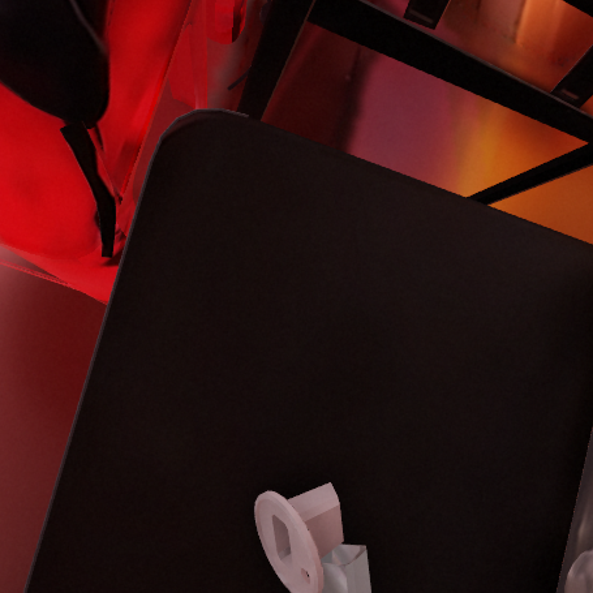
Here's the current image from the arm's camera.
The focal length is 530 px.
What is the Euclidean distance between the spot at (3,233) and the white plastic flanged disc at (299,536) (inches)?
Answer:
approx. 14.3 in
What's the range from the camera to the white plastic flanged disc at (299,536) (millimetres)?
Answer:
approx. 149 mm
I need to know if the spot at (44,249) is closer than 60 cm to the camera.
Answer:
yes
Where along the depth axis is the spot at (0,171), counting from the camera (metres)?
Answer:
approx. 0.416 m
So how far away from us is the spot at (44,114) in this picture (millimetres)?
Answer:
approx. 425 mm
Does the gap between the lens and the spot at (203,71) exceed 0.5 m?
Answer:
yes
